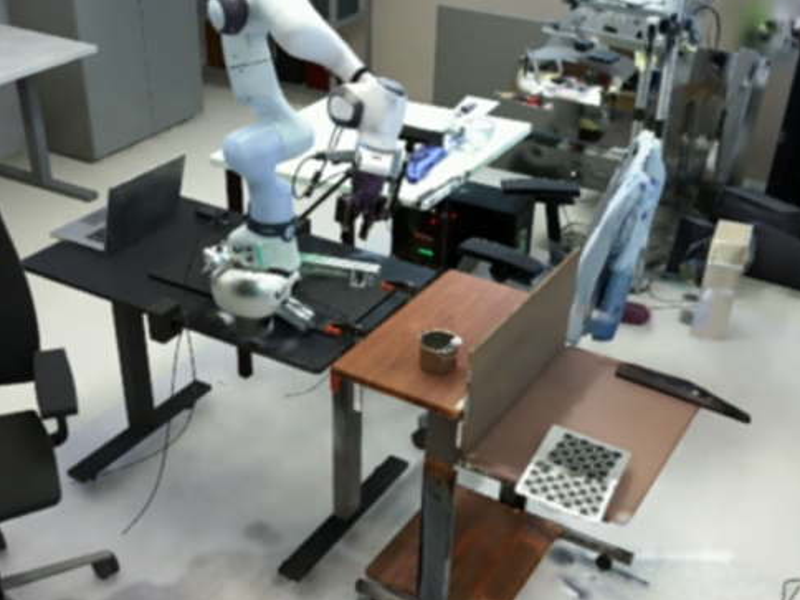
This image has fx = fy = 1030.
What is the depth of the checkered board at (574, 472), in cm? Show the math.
True size: about 19.4 cm
Edge pixels: (534, 456), (614, 489)
Size in the image = sqrt((614 - 534)^2 + (489 - 456)^2) = 87 px
Depth = focal length * true size / size in the image = 1030 * 19.4 / 87 = 229.7 cm
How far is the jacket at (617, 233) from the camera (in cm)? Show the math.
True size: about 62.8 cm
Edge pixels: (588, 328), (650, 132)
Size in the image = sqrt((650 - 588)^2 + (328 - 132)^2) = 206 px
Depth = focal length * true size / size in the image = 1030 * 62.8 / 206 = 314.0 cm
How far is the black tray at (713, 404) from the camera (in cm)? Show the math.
True size: about 35.2 cm
Edge pixels: (616, 365), (748, 413)
Size in the image = sqrt((748 - 616)^2 + (413 - 365)^2) = 140 px
Depth = focal length * true size / size in the image = 1030 * 35.2 / 140 = 259.0 cm
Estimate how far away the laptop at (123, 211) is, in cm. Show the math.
True size: about 37.2 cm
Edge pixels: (66, 242), (181, 181)
Size in the image = sqrt((181 - 66)^2 + (242 - 181)^2) = 130 px
Depth = focal length * true size / size in the image = 1030 * 37.2 / 130 = 294.7 cm
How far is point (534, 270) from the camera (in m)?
2.964
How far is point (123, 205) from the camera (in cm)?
284.9
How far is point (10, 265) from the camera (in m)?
2.525
